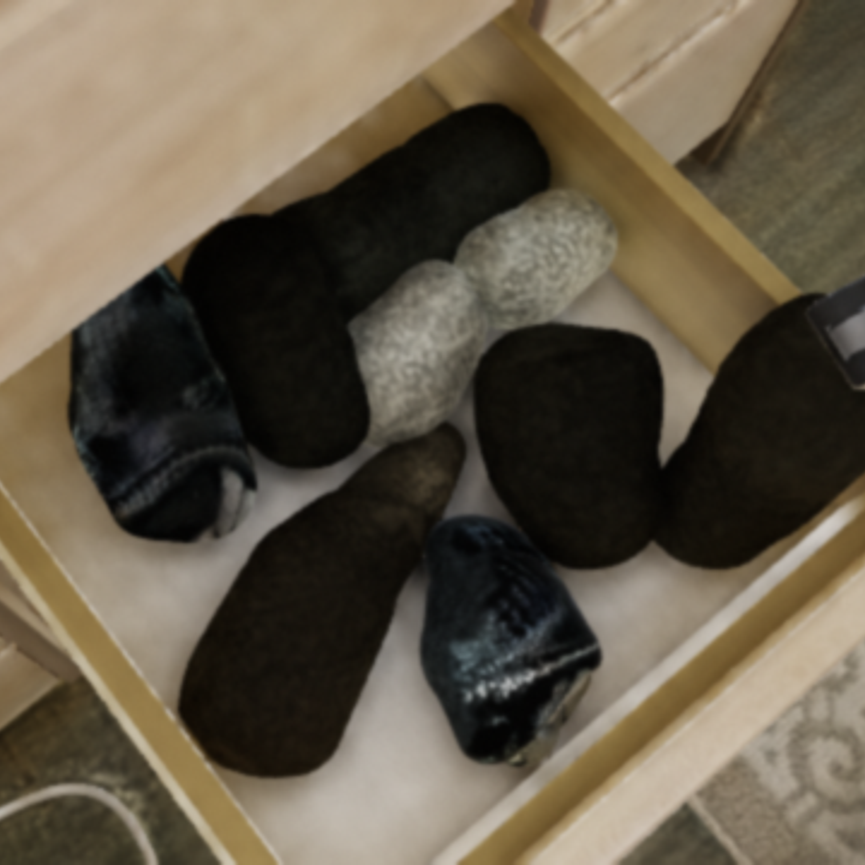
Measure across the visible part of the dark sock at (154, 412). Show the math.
True size ≈ 7.0 cm
Endpoints: (75, 439), (227, 389)
Size in pixels = sqrt((227 - 75)^2 + (439 - 389)^2) = 160 px
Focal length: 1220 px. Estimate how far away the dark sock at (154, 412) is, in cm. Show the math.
Depth = focal length * true size / size in pixels = 1220 * 7.0 / 160 = 53.4 cm
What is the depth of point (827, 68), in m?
1.312
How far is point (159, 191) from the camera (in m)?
0.288
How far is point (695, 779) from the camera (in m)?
0.430
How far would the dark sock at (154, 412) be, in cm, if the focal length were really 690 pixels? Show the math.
Depth = focal length * true size / size in pixels = 690 * 7.0 / 160 = 30.2 cm
